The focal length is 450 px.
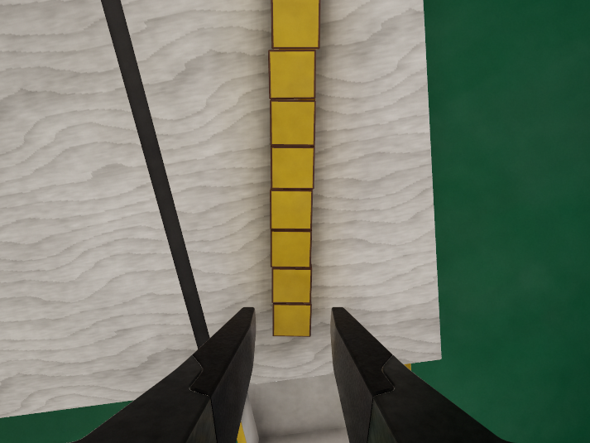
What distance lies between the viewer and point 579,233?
26.4 centimetres

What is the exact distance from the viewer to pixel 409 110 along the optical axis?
150 millimetres

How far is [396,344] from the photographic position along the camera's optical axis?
0.600ft

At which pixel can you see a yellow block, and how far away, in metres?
[291,320], 0.162 metres

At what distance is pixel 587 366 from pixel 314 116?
0.915 feet

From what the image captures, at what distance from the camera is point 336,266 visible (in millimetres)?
170

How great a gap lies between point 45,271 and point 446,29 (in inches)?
8.37

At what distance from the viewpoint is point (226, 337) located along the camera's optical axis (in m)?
0.12

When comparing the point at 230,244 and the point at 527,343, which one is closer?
the point at 230,244

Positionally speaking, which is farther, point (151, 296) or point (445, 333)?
point (445, 333)

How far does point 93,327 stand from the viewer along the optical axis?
0.18 meters

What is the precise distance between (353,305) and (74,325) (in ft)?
0.36

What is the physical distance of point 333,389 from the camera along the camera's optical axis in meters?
0.23

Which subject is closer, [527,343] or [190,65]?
[190,65]

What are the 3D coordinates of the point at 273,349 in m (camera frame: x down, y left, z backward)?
(0.052, 0.009, -0.183)

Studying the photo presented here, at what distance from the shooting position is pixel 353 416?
4.62 inches

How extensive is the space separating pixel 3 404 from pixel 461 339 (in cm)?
25.1

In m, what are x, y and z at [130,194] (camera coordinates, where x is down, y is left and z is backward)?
(-0.010, 0.058, -0.160)
